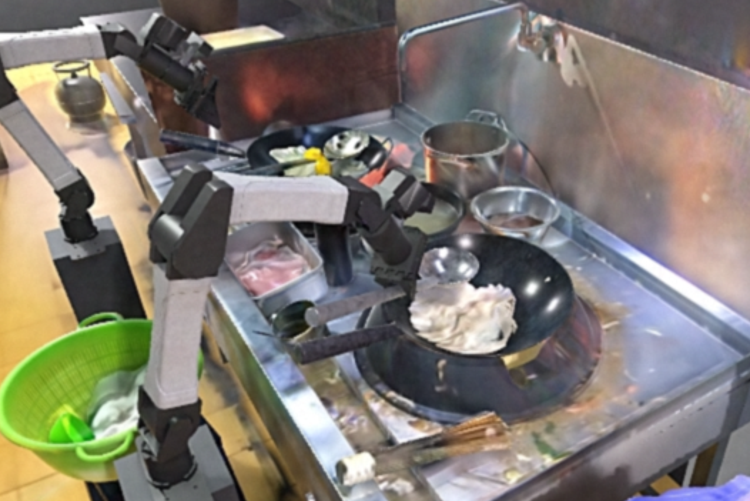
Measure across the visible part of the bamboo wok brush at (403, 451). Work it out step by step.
Actual size ≈ 29.6 cm
Edge pixels: (335, 468), (508, 427)
Apparent size = √((508 - 335)² + (468 - 427)²) = 178 px
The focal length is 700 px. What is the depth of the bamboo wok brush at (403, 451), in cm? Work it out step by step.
Depth = focal length · actual size / apparent size = 700 · 29.6 / 178 = 116.4 cm
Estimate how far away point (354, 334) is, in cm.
122.7
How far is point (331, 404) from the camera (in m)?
1.30
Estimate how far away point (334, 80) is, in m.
2.21
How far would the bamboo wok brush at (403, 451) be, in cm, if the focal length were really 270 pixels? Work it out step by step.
Depth = focal length · actual size / apparent size = 270 · 29.6 / 178 = 44.9 cm
